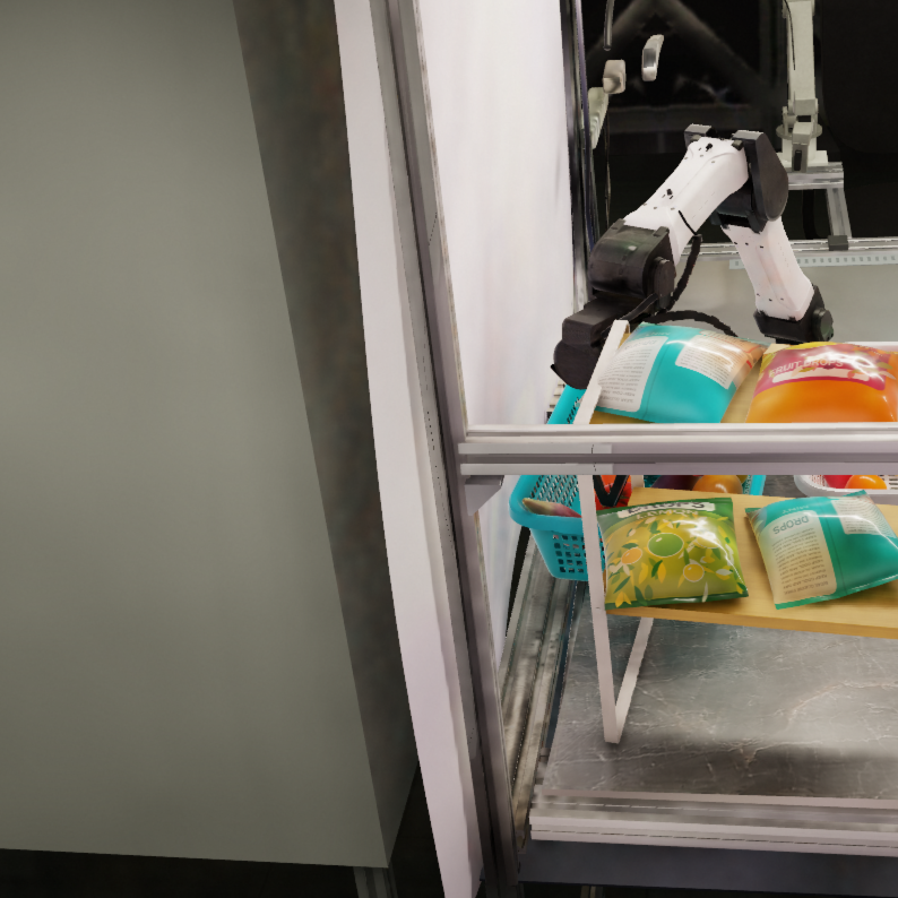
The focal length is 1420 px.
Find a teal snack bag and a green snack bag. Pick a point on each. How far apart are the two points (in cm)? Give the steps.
Teal snack bag: pixel (836, 530), depth: about 127.7 cm
Green snack bag: pixel (636, 549), depth: about 129.6 cm
Difference in the image plane: about 17.9 cm
Depth difference = 129.6 - 127.7 = 1.9 cm
Distance = sqrt(difference in the image plane^2 + depth difference^2) = sqrt(17.9^2 + 1.9^2) = 18.0 cm
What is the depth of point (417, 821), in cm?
231.9
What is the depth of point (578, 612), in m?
1.564
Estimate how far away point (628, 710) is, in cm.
139.6
